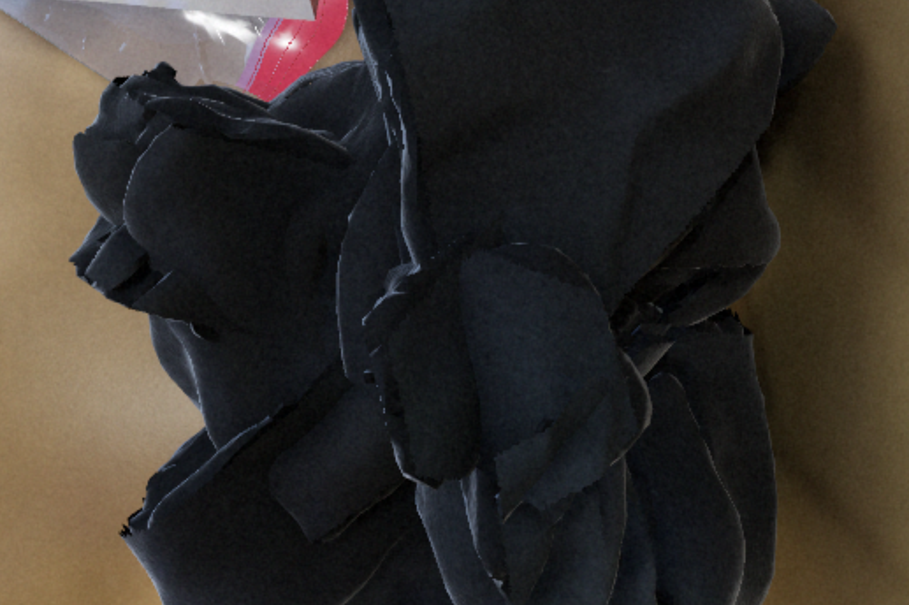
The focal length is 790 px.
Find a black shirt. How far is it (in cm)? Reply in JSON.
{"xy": [512, 273], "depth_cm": 20.2}
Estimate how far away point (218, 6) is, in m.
0.379
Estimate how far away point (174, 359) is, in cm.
31.7
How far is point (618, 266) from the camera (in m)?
0.215
